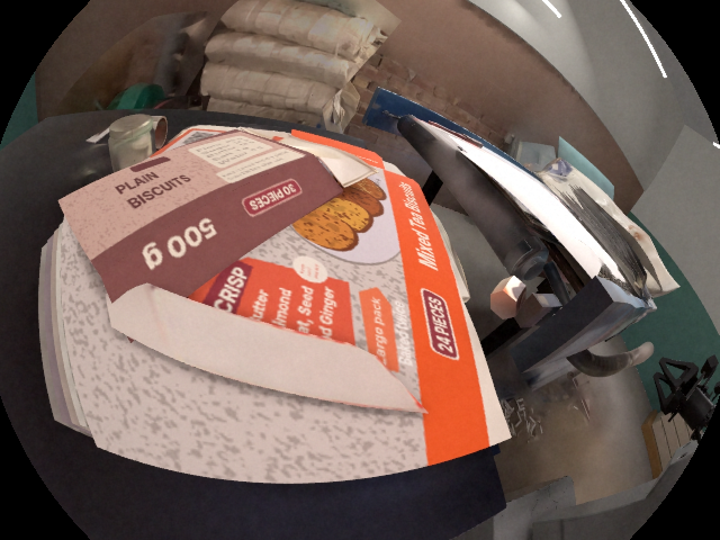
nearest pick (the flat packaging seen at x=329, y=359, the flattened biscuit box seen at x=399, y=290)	the flat packaging
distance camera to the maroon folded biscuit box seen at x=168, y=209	18.9 cm
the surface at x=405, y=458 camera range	13.8 cm
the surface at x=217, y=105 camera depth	96.1 cm
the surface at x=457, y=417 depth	16.9 cm
